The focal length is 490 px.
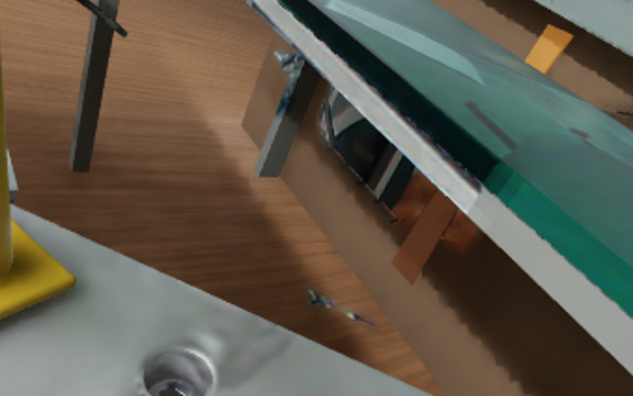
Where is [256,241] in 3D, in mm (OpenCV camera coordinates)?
(-162, 129, 1389)

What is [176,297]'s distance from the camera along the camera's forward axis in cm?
11.4

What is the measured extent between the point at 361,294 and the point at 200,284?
0.458 metres

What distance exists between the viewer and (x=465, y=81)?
1.780 ft

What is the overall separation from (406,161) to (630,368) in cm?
102.3

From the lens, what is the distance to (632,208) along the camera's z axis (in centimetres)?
39.9

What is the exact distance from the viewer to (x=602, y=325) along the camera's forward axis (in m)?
0.296

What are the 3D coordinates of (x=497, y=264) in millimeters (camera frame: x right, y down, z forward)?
(413, 152, 1072)

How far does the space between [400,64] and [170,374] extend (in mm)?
416

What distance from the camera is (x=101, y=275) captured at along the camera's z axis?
111 mm

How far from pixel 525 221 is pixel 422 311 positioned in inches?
37.42

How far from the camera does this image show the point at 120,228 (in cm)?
122.5

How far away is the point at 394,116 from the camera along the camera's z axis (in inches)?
17.14

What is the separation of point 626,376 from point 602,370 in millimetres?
43

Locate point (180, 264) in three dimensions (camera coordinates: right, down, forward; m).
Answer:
(-0.325, 0.165, 1.202)

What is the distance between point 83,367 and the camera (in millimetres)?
92

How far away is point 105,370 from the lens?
0.093m

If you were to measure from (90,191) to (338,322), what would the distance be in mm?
719
